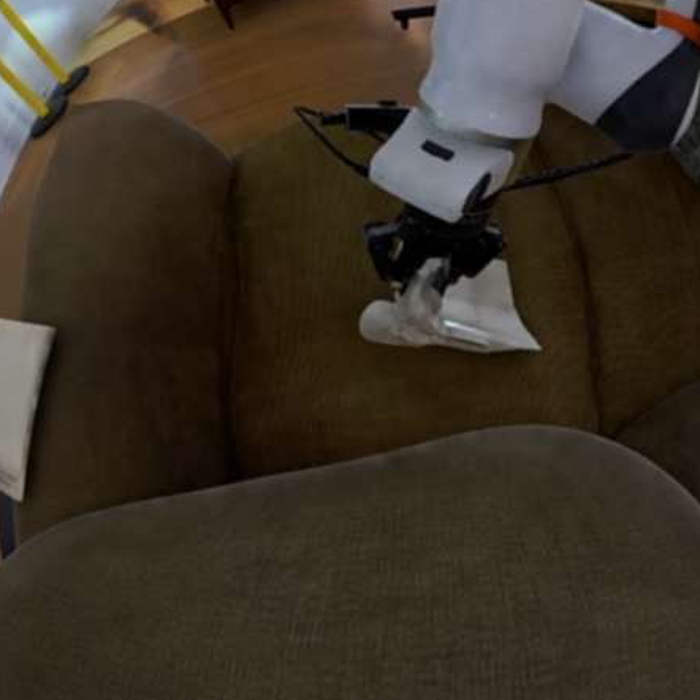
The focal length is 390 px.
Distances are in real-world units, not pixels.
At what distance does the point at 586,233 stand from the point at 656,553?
0.518 meters

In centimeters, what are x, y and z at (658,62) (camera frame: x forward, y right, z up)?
(14.5, 19.3, 18.4)

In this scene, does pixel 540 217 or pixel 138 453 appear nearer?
pixel 138 453

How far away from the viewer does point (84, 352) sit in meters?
0.352

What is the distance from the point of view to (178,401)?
445 mm

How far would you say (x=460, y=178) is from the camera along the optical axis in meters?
0.208

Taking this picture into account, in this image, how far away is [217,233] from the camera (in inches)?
23.31

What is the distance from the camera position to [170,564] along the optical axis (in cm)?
19.6

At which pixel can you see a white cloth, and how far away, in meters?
(474, 314), 0.489 meters

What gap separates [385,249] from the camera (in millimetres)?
333

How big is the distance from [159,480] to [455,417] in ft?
1.225

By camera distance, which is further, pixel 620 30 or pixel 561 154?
pixel 561 154

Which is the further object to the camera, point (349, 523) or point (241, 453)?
point (241, 453)

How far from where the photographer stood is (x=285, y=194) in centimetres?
59.6

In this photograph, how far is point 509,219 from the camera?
535 millimetres

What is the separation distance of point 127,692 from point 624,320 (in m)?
0.685

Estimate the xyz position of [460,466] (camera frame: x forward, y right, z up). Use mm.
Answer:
(287, 85, -91)

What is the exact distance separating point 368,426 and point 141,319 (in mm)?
317
